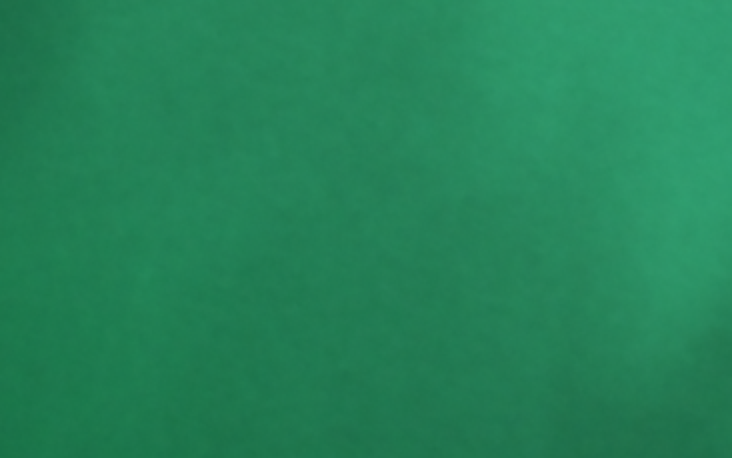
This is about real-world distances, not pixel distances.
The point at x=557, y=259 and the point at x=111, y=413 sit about 4.1 inches from each other.
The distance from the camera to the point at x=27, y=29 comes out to 13.1 inches.
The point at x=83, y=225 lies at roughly 12.6 inches from the camera.
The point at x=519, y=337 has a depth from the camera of 12.2 inches.
